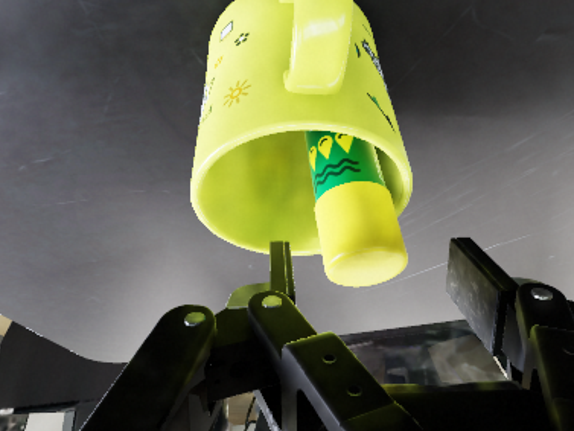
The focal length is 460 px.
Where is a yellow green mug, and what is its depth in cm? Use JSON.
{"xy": [282, 38], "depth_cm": 18.0}
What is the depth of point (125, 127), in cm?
28.1
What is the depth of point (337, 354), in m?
0.089
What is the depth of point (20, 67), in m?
0.245
